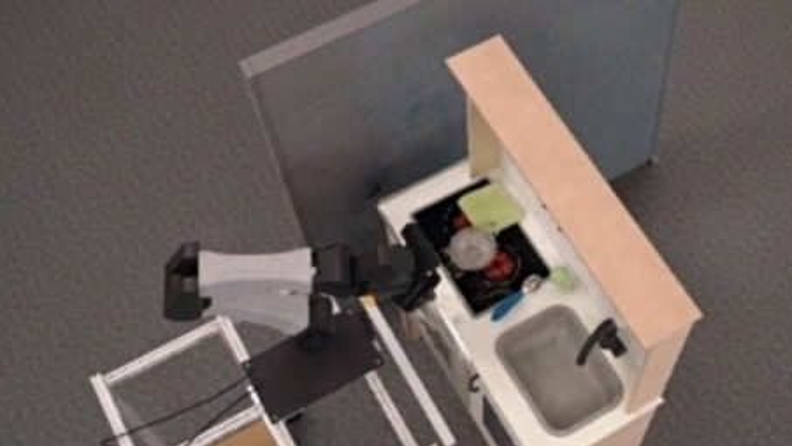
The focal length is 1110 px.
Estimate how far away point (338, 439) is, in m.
2.736
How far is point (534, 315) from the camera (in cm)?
217.3
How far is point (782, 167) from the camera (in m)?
3.152
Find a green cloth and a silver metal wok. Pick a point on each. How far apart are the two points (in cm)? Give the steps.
Green cloth: pixel (473, 204), depth: about 227.7 cm
Silver metal wok: pixel (469, 241), depth: about 223.7 cm
Gap in the image plane: about 7.5 cm
Depth gap = 227.7 - 223.7 = 4.0 cm
Total distance = sqrt(gap in the image plane^2 + depth gap^2) = sqrt(7.5^2 + 4.0^2) = 8.5 cm
